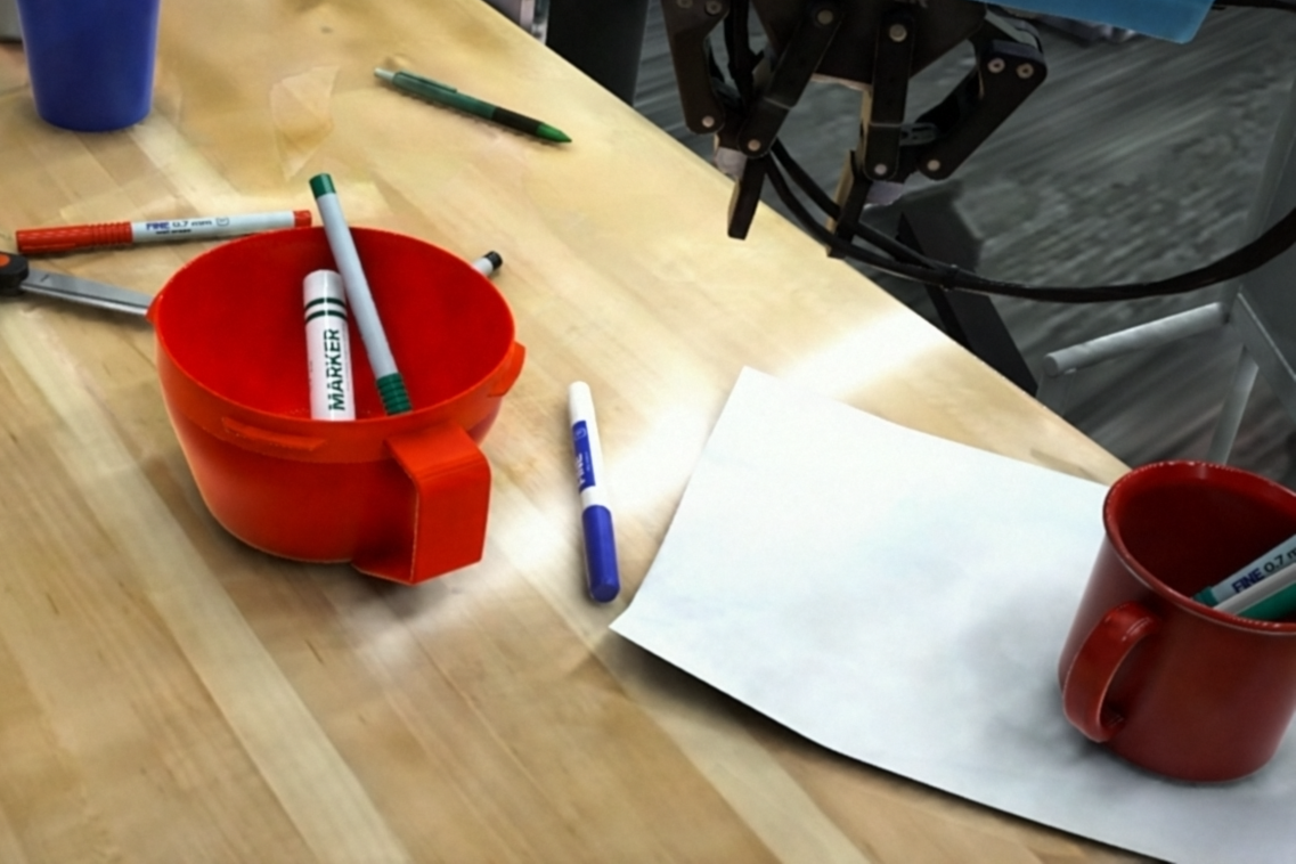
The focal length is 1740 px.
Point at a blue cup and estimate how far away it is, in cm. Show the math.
Pixel: (65, 16)
Endpoints: (20, 25), (158, 25)
Span in pixels = 158 − 20 = 138 px
True span ≈ 7.1 cm
Distance from the camera = focal length × true span ÷ span in pixels = 1740 × 7.1 ÷ 138 = 89.5 cm
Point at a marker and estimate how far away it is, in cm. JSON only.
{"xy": [593, 464], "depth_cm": 71.8}
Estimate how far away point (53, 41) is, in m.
0.91
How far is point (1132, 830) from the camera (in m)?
0.59
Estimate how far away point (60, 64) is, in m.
0.92
